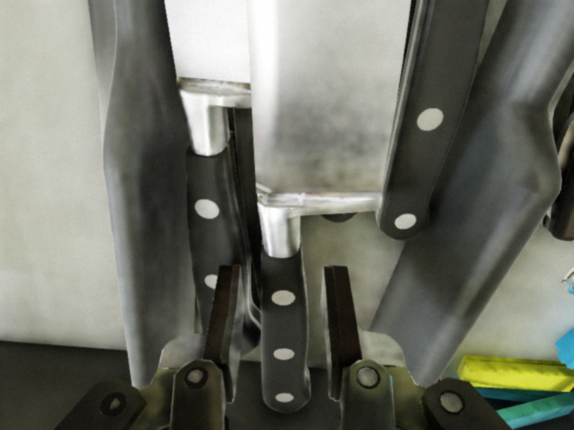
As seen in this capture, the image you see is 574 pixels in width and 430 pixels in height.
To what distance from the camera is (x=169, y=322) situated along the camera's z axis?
167 millimetres

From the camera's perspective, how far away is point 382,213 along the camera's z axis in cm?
14.3

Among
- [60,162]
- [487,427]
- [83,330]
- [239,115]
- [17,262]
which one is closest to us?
[487,427]

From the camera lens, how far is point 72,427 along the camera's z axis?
0.313 feet

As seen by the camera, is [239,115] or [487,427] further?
[239,115]

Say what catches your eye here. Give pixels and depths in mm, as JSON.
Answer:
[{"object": "yellow clip", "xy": [562, 378], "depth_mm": 199}]

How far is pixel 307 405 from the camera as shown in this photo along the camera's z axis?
20.6 centimetres

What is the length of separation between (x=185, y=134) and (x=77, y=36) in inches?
1.52

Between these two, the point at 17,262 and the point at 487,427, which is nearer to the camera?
the point at 487,427

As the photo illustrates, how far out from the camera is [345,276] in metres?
0.14

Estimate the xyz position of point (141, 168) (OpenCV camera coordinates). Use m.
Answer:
(-0.038, -0.012, 0.113)

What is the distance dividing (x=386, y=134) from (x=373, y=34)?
0.03 metres

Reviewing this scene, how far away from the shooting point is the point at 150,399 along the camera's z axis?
10.6 centimetres

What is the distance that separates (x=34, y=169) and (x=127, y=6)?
0.242 feet

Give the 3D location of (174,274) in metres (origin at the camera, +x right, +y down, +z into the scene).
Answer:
(-0.041, 0.021, 0.157)

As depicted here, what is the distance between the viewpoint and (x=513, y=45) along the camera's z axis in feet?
0.38

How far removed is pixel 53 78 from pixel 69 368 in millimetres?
138

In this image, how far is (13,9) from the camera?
0.378ft
